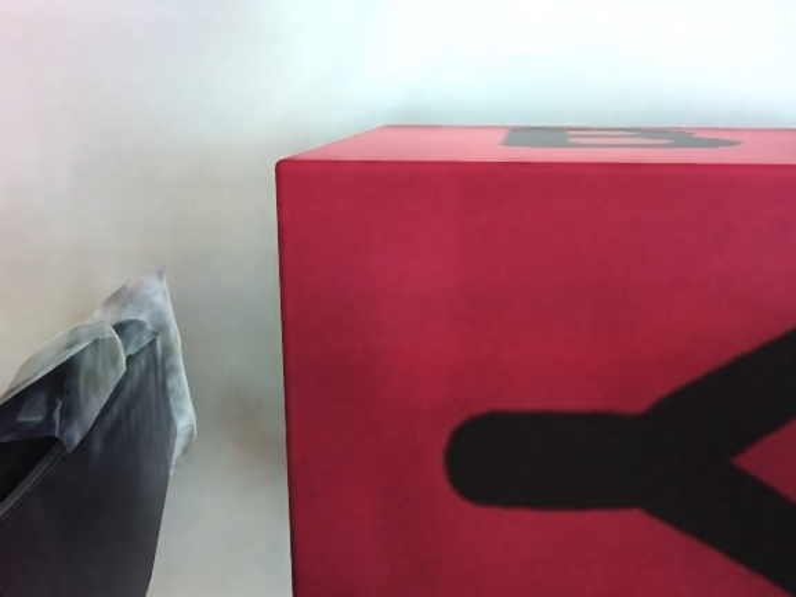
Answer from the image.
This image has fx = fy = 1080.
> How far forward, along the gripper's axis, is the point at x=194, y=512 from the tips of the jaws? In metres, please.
Roughly 0.021m.
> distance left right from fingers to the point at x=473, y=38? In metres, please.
From here, 0.012m to the left.
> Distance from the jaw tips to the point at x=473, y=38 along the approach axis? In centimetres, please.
Approximately 4.4cm.
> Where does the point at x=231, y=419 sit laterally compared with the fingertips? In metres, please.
About 0.043m to the left, I think.
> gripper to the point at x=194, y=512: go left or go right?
Confirmed: left.
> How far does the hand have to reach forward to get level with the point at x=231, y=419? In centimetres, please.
Around 2.6cm to go.
